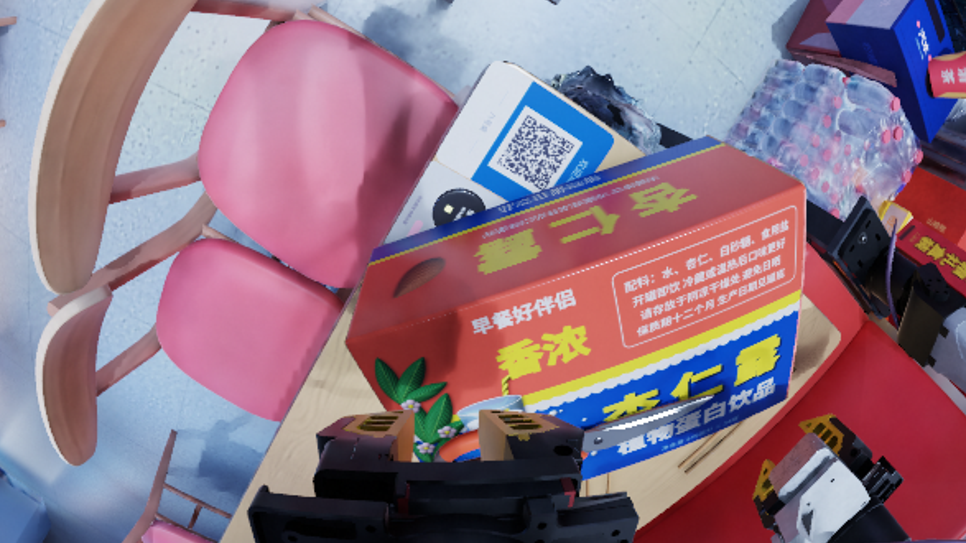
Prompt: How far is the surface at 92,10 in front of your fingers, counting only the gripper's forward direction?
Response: 13.2 centimeters

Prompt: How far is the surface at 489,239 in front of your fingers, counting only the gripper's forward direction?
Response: 15.1 centimeters

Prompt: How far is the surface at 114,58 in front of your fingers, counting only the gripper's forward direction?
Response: 19.8 centimeters

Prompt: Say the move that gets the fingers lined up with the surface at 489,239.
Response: 3.5 centimeters to the right; 6.0 centimeters up

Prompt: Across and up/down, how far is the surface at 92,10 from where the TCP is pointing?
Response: 29.9 centimeters to the left; 26.3 centimeters up

